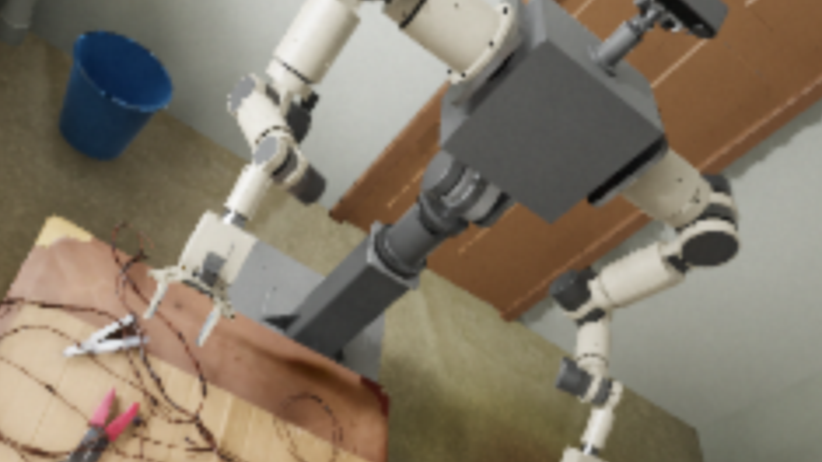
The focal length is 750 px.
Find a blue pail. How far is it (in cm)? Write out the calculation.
Location: (131, 75)
Endpoints: (103, 160), (129, 38)
Span in pixels = √((129 - 103)² + (160 - 38)²) = 125 px
True span ≈ 36.6 cm
Distance = focal length × true span / span in pixels = 750 × 36.6 / 125 = 219.6 cm
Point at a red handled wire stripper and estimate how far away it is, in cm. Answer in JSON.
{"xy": [82, 460], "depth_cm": 106.8}
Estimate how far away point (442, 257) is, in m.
2.936
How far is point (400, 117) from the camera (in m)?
2.505
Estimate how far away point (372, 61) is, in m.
2.364
